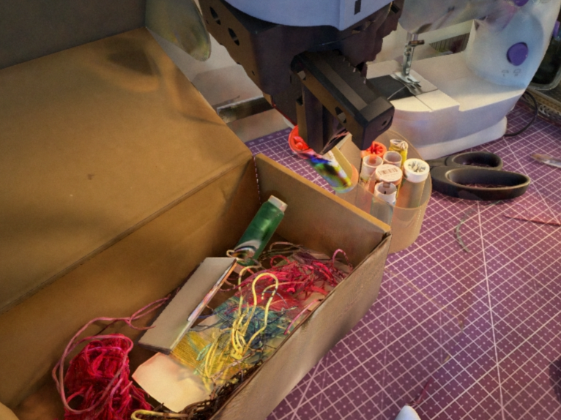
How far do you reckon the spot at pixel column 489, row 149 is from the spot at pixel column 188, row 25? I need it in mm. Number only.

302

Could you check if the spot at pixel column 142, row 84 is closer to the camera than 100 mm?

no

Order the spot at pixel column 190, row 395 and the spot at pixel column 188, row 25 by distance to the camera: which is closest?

spot at pixel column 190, row 395

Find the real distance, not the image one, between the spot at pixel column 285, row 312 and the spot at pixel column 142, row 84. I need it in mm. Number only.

174

